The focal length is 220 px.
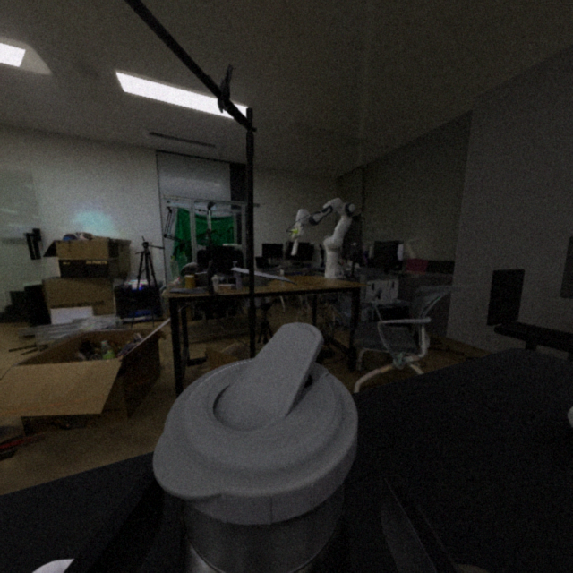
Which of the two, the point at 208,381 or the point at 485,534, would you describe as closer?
the point at 208,381

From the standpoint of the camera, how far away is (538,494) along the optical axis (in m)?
0.28

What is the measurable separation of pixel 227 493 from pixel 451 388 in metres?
0.61

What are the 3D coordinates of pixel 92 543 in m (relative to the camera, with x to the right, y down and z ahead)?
(-0.054, 0.072, 0.060)

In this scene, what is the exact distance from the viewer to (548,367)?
0.59 metres

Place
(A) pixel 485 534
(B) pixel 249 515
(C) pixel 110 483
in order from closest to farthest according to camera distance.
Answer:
(B) pixel 249 515 < (A) pixel 485 534 < (C) pixel 110 483

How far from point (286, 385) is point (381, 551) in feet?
0.91

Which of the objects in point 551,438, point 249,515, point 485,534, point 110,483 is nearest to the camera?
point 249,515

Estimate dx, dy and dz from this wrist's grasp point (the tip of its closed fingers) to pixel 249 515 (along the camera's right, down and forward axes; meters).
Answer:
(-0.005, -0.016, -0.035)

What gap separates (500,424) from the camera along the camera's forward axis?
0.39 meters

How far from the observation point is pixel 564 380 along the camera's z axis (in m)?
0.53

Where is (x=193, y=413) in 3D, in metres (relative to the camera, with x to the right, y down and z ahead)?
(-0.039, 0.054, 0.092)

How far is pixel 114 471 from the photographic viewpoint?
305 mm

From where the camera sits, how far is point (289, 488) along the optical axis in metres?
0.07

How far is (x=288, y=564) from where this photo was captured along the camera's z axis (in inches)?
2.93

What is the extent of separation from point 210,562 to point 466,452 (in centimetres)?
43.2

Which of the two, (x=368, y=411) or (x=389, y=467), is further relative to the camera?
(x=368, y=411)

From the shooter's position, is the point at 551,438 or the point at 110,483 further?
the point at 551,438

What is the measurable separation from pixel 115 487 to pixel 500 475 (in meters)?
0.52

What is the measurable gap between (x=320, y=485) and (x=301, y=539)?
0.03m

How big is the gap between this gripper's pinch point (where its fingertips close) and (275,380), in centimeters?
3.8

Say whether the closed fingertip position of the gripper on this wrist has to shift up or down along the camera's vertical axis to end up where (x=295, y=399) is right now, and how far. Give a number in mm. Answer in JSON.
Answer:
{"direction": "up", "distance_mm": 33}

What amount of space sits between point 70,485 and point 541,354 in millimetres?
1133

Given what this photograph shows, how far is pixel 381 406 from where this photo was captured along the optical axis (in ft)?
1.44

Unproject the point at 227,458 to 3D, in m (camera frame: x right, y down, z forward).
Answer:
(-0.020, 0.057, 0.072)

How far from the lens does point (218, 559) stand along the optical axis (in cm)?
7.5

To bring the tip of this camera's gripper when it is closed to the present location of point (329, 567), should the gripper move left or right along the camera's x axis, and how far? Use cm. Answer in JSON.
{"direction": "right", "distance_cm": 2.2}
